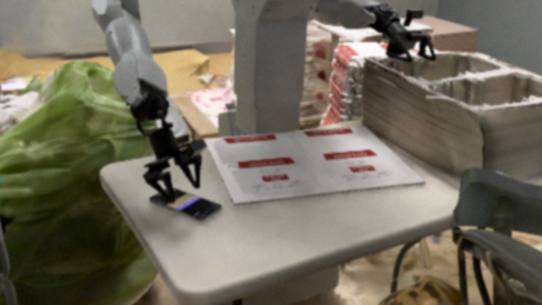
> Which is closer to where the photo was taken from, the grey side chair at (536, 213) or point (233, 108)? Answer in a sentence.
It's the grey side chair at (536, 213).
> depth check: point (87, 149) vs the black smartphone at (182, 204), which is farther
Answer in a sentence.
Point (87, 149) lies farther out.
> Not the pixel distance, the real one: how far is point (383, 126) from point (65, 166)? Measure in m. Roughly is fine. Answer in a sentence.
The distance is about 0.9m.
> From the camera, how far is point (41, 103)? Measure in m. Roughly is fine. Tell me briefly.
Looks like 1.8m.
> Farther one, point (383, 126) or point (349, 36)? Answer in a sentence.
Point (349, 36) is further.
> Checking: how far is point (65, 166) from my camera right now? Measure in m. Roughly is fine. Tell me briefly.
About 1.7m.
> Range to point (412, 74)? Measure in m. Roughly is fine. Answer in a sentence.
It's about 1.9m away.
